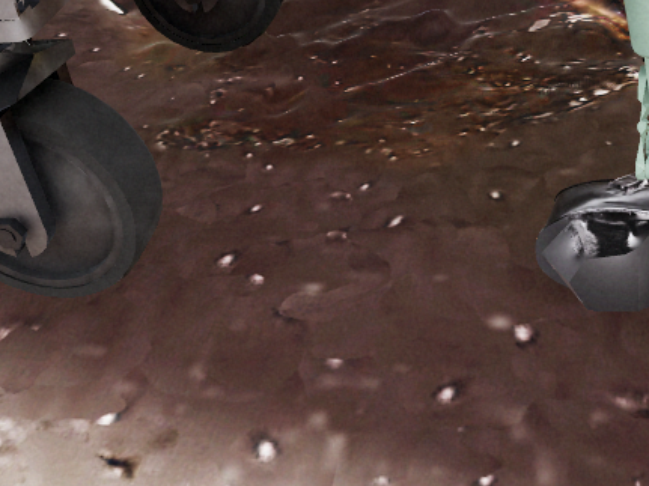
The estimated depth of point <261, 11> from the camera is 821 mm.
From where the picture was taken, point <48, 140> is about 518 mm away.
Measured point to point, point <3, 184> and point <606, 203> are 350 mm apart.
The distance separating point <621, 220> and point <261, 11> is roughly 433 mm.
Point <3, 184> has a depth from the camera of 522 mm.
